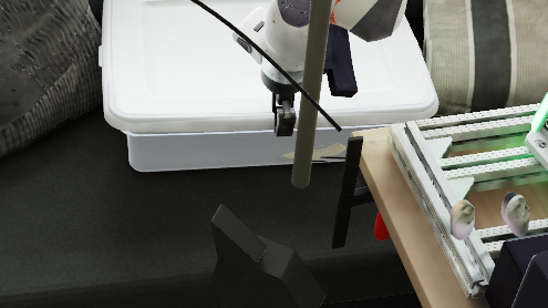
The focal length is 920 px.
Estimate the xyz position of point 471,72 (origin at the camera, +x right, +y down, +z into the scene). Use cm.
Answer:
(36.7, -15.2, 170.1)

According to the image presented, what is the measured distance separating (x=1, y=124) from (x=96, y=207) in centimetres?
21.6

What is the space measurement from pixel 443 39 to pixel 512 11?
0.143 metres

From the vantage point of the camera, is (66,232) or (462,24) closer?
(66,232)

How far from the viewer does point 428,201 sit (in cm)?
117.8

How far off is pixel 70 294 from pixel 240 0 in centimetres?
65.8

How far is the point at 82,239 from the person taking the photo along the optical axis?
151.5 cm

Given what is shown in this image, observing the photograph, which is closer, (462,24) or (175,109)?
(175,109)

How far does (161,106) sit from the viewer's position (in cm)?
151.2

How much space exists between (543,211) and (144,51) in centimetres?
75.6

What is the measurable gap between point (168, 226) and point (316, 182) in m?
0.275

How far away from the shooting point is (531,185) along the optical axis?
125.6cm

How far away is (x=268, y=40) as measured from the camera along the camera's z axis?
4.186 feet

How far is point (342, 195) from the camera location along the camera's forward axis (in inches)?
50.81

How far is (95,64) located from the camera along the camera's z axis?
5.469 ft

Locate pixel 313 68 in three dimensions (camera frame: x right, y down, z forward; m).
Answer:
(0.047, -0.101, 1.082)

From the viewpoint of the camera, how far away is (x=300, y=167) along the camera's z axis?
3.955 feet

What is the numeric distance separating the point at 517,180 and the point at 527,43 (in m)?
0.545

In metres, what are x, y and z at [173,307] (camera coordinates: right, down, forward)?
(-0.164, 0.250, 1.512)

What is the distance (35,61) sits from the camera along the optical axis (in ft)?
5.184
